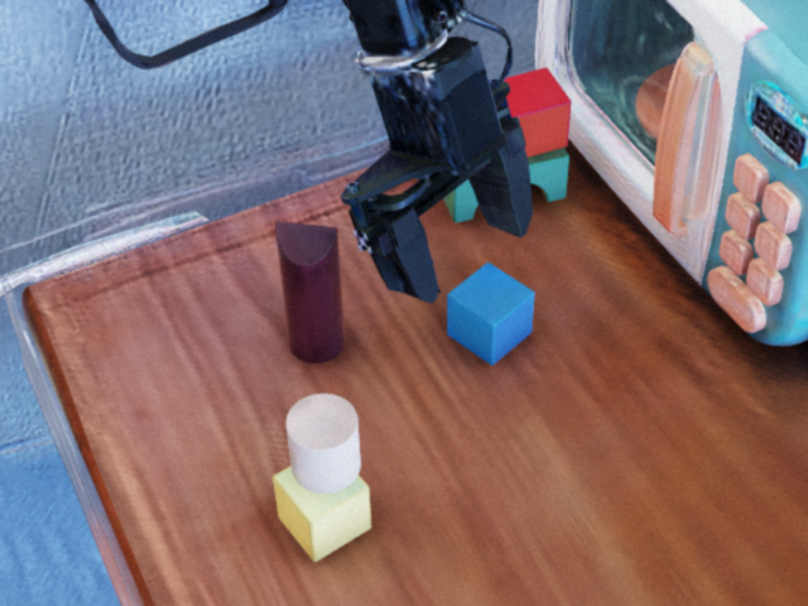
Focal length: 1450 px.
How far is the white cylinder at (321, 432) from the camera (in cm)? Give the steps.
True size ~ 4.1 cm
Edge pixels: (319, 394), (326, 493)
Apparent size = sqrt((326 - 319)**2 + (493 - 394)**2) = 99 px
Depth = focal length * true size / apparent size = 1450 * 4.1 / 99 = 60.1 cm
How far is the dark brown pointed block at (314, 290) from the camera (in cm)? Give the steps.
True size ~ 2.7 cm
Edge pixels: (282, 293), (342, 289)
Apparent size = sqrt((342 - 282)**2 + (293 - 289)**2) = 60 px
Depth = focal length * true size / apparent size = 1450 * 2.7 / 60 = 65.3 cm
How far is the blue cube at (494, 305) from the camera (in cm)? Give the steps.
True size ~ 3.9 cm
Edge pixels: (466, 347), (513, 278)
Apparent size = sqrt((513 - 466)**2 + (347 - 278)**2) = 83 px
Depth = focal length * true size / apparent size = 1450 * 3.9 / 83 = 68.1 cm
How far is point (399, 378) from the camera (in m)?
0.67
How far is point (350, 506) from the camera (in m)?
0.59
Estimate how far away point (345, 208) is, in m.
0.75
